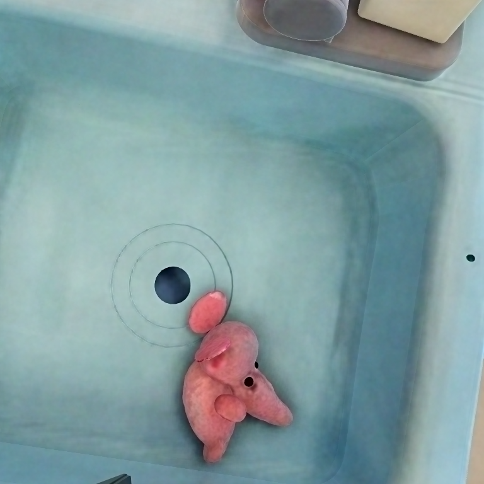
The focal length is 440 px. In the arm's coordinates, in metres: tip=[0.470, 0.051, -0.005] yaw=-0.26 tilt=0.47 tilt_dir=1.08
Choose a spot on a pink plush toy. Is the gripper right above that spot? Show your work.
Pink plush toy: at (213, 380)
Spot straight below the gripper: (229, 433)
Offset right in the image ≈ -0.010 m
Offset up in the image ≈ 0.024 m
Image right, in the arm's axes = (cos(yaw), sin(yaw)) = (cos(-0.26), sin(-0.26)) = (0.966, -0.257)
Image up, in the arm's axes = (-sin(yaw), cos(yaw)) = (0.257, 0.966)
Move = offset right * image right + offset up * image up = -0.010 * (0.966, -0.257) + 0.024 * (0.257, 0.966) = (-0.003, 0.026) m
New position = tip + move = (0.470, 0.051) + (-0.003, 0.026) = (0.467, 0.077) m
Length of the move = sqrt((-0.003)^2 + 0.026^2) = 0.026 m
Lined up (within 0.02 m)? 0.026 >= 0.02, so no
